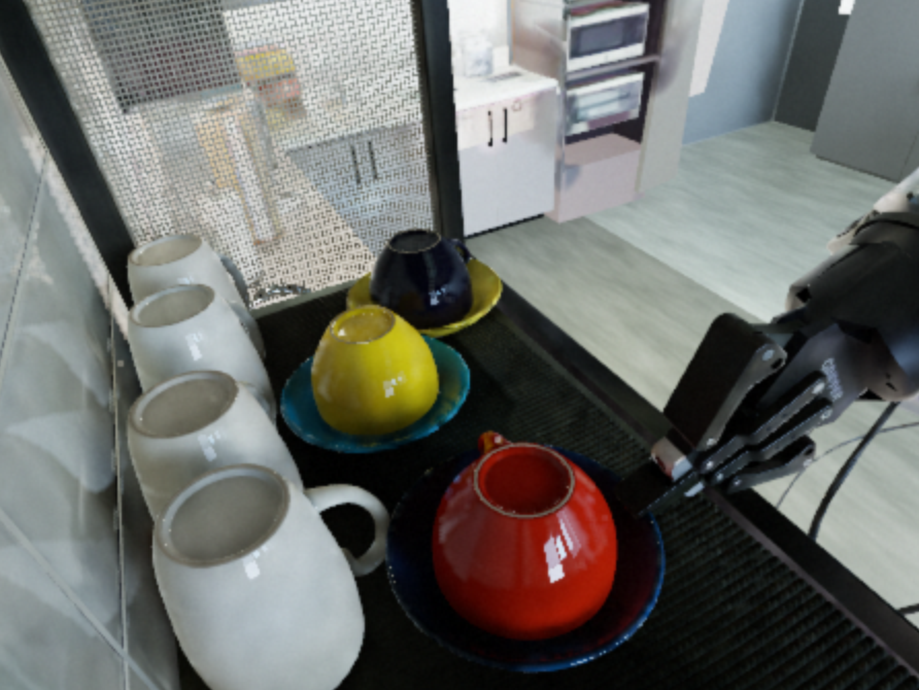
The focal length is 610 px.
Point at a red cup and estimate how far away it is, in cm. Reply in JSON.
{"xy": [516, 540], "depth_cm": 25.6}
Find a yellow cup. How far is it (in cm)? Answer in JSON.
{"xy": [396, 373], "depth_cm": 39.8}
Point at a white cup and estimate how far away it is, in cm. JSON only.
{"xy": [227, 577], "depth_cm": 23.1}
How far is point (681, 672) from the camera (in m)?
0.282
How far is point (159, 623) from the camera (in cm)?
31.8
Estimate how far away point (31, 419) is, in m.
0.249
